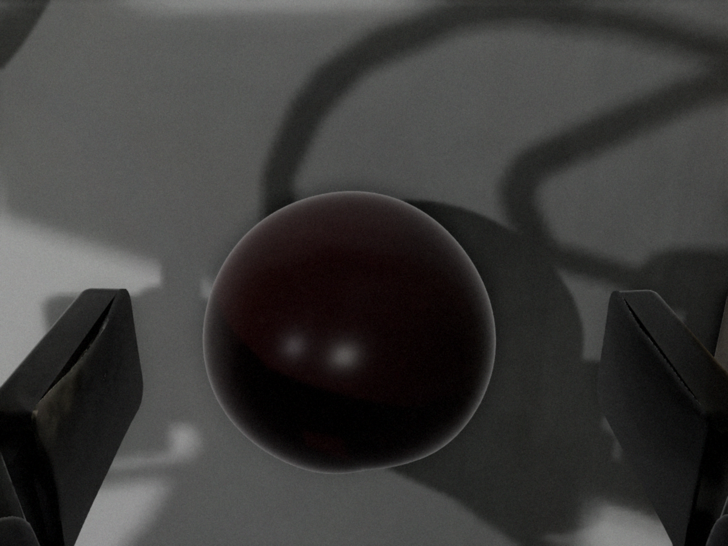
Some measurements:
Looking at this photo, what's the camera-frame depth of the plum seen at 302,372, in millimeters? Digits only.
113
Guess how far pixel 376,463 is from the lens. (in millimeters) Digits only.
123
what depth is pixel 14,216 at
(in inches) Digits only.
6.1
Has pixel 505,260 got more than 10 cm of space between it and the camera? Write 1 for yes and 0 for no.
1
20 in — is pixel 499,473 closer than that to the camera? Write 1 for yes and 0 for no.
1
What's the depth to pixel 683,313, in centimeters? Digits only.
16.5
